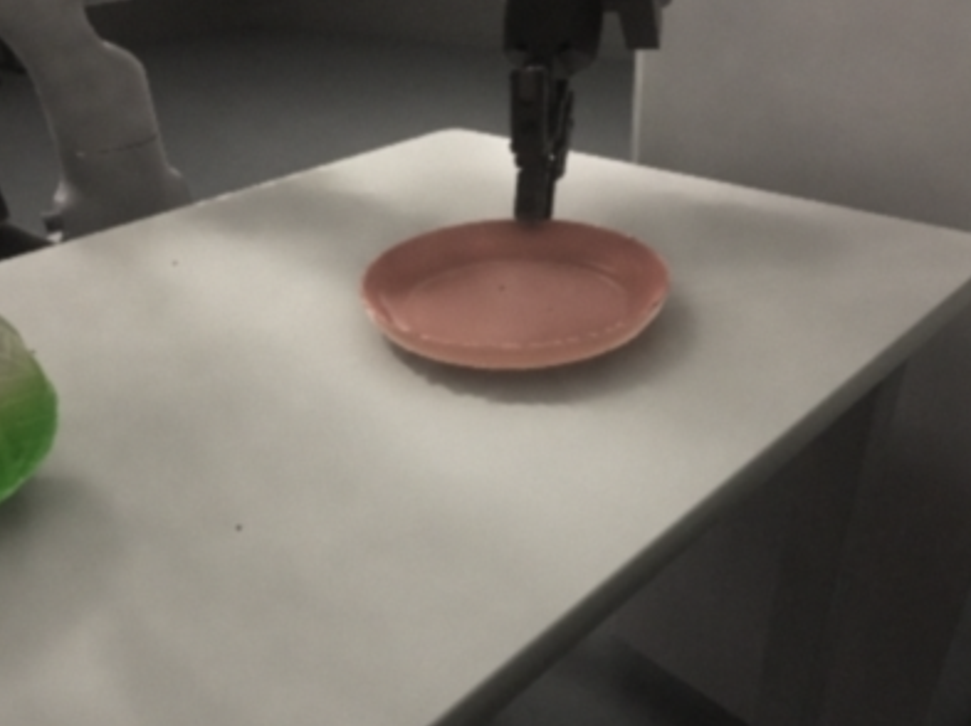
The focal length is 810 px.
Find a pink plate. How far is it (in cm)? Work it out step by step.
Location: (539, 295)
Edge pixels: (360, 292), (666, 292)
Apparent span = 666 − 360 = 306 px
Actual span ≈ 19.6 cm
Depth = focal length × actual span ÷ apparent span = 810 × 19.6 ÷ 306 = 51.9 cm
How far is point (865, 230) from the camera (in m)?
0.622
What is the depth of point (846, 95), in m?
0.690
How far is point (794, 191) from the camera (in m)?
0.756
